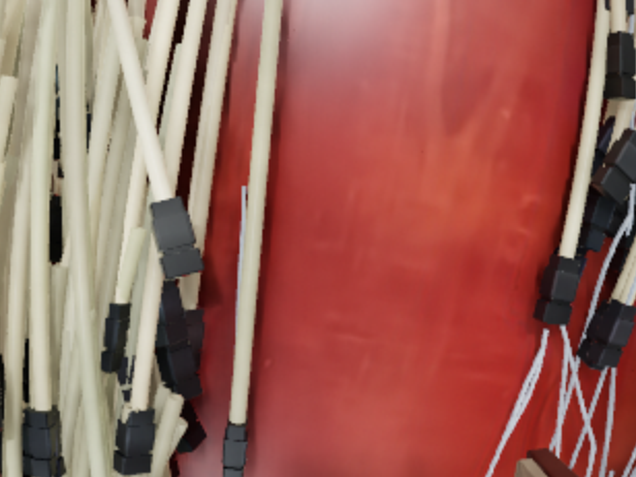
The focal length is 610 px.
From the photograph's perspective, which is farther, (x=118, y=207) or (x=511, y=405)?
(x=511, y=405)

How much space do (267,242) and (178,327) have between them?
0.039 metres

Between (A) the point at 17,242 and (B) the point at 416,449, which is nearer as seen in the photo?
(A) the point at 17,242

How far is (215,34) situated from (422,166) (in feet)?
0.248

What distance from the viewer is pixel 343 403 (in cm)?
20.0

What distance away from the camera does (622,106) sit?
177 mm

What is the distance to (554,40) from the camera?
187 millimetres

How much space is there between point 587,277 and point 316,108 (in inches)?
4.20

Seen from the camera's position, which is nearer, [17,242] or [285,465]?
[17,242]

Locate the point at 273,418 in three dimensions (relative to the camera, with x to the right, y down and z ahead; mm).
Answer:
(-14, 60, 200)

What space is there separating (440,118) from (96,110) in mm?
105

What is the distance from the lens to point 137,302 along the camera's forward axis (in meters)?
0.176

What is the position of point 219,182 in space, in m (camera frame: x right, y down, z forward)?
(-0.031, -0.018, 0.191)

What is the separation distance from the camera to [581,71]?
0.188 metres

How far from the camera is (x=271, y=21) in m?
0.169

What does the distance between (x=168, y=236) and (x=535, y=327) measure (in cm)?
12.3

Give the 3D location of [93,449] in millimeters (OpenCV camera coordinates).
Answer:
(-65, 62, 165)

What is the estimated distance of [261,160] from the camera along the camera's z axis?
0.568 feet

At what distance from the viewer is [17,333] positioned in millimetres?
161

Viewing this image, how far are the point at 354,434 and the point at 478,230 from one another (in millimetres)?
80

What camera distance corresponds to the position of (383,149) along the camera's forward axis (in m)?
0.191
